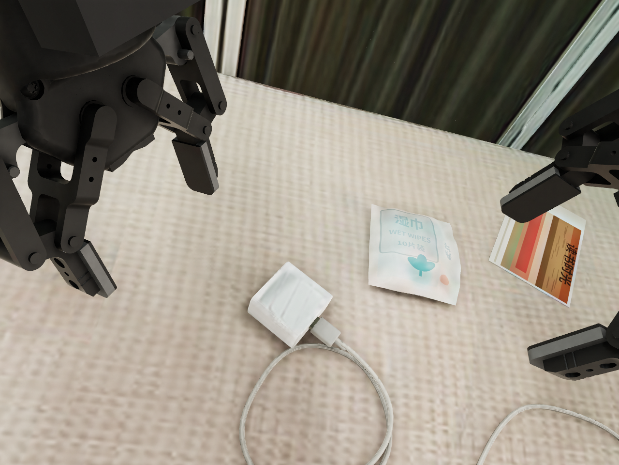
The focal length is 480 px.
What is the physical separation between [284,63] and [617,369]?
1.902 feet

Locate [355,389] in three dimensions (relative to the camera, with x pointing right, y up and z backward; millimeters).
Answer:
(38, -128, -388)

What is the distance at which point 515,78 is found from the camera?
0.662 m

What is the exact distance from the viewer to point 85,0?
0.125 m

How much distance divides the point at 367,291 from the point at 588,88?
17.79 inches

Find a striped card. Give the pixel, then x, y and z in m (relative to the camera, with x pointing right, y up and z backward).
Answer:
(518,253), at (0.226, -0.023, -0.514)

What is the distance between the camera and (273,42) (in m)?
0.647

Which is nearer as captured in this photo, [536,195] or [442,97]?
[536,195]

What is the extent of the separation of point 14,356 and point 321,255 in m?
0.259

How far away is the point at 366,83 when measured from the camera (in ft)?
2.258

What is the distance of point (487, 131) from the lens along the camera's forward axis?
2.432ft

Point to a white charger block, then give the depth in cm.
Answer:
(284, 292), 39.2 cm

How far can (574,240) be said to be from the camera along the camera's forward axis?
21.55 inches

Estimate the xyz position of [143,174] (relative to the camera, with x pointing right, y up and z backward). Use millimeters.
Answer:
(-160, 56, -459)

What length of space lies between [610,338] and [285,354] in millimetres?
247

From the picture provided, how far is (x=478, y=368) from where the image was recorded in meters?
0.426

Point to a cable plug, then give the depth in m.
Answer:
(328,330), 0.393 m

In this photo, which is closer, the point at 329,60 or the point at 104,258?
the point at 104,258

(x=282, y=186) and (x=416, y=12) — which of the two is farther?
(x=416, y=12)

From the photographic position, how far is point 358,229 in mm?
483

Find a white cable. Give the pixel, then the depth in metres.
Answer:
[388,410], 0.375 metres
